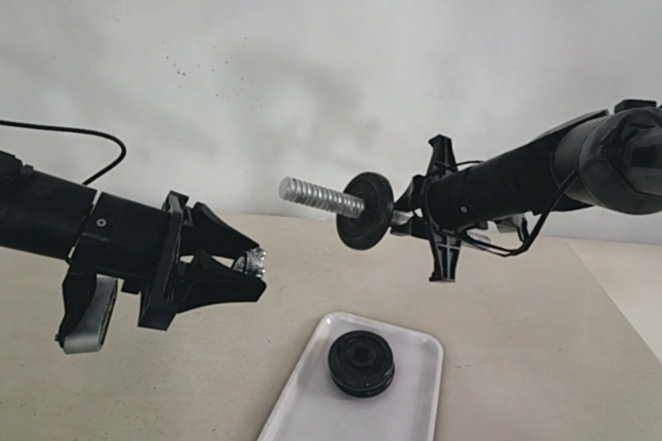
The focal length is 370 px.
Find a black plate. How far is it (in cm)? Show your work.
Location: (376, 209)
Edge pixels: (354, 250), (376, 173)
Apparent span = sqrt((376 - 354)**2 + (250 - 173)**2) = 80 px
Actual span ~ 9.1 cm
Distance = focal length * actual span / apparent span = 370 * 9.1 / 80 = 42.1 cm
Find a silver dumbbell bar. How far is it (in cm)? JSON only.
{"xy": [302, 195], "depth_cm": 37.0}
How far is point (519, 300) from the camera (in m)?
0.698
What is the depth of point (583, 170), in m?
0.202
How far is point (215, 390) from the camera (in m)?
0.498
